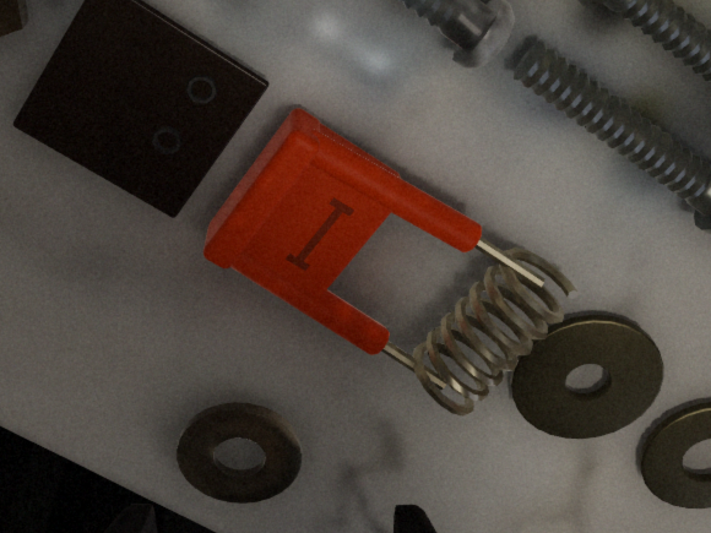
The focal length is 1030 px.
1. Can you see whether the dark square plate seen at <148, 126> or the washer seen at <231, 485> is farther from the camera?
washer
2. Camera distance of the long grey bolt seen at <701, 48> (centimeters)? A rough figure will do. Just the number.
11
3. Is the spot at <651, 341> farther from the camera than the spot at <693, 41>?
Yes.
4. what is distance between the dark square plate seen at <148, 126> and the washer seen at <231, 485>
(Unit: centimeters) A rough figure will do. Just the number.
6
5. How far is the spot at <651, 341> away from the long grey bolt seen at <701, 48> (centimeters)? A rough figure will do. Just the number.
4
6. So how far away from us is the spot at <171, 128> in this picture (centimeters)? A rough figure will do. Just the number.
12
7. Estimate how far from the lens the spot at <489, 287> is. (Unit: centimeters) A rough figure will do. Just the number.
13
